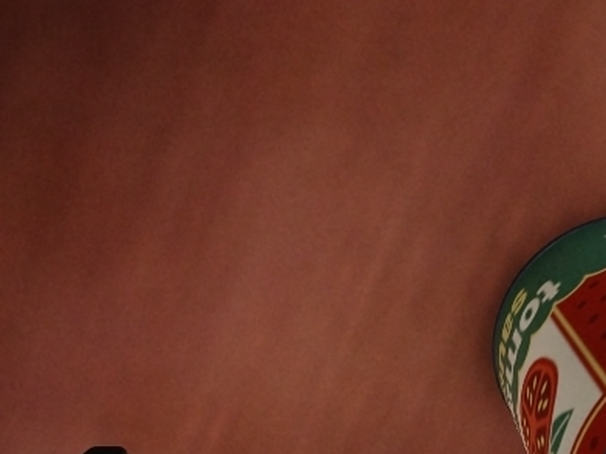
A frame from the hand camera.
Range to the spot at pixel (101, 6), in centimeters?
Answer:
19.3 cm.
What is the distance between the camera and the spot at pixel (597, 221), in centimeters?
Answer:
19.6 cm.
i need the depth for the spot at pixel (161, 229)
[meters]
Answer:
0.204 m.
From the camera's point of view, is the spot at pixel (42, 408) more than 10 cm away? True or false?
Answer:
True.
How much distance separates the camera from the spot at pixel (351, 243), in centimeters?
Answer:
20.3 cm.
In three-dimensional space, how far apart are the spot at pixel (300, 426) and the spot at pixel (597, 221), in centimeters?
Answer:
9.1 cm.
